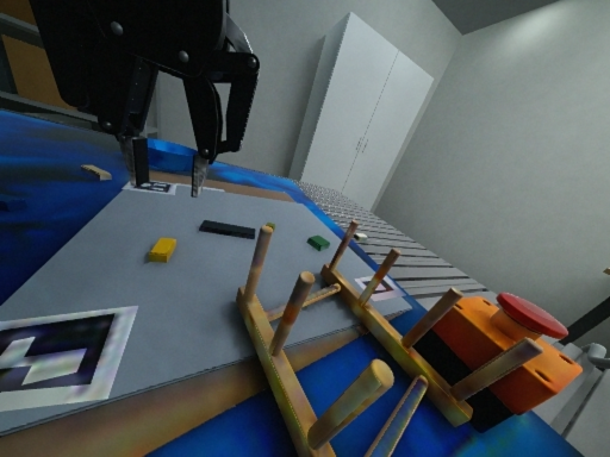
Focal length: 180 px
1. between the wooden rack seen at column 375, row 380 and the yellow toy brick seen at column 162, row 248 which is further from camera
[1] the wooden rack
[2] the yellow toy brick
[2]
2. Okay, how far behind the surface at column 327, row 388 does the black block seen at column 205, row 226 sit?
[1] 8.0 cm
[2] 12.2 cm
[2]
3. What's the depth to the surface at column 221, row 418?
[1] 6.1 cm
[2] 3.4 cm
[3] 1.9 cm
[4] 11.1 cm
[4]
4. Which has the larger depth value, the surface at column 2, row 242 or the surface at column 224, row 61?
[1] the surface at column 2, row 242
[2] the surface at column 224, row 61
[1]
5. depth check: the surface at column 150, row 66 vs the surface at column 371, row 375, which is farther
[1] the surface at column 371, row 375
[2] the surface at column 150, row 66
[2]
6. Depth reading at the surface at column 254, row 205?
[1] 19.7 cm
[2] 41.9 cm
[2]
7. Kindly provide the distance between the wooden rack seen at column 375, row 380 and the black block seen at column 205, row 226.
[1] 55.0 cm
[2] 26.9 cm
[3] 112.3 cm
[2]
